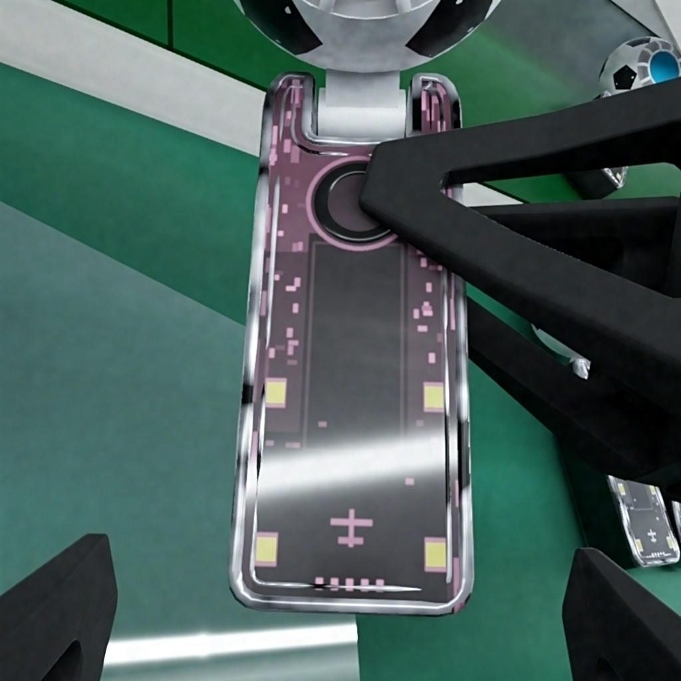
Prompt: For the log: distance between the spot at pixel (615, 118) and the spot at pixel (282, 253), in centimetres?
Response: 6.6 centimetres

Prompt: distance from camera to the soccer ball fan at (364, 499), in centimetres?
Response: 12.3 centimetres

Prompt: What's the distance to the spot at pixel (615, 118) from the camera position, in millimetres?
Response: 131 millimetres

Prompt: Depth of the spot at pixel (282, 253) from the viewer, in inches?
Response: 5.4 inches

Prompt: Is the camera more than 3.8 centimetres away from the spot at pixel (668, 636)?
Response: yes

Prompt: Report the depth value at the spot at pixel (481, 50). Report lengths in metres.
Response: 0.529 metres

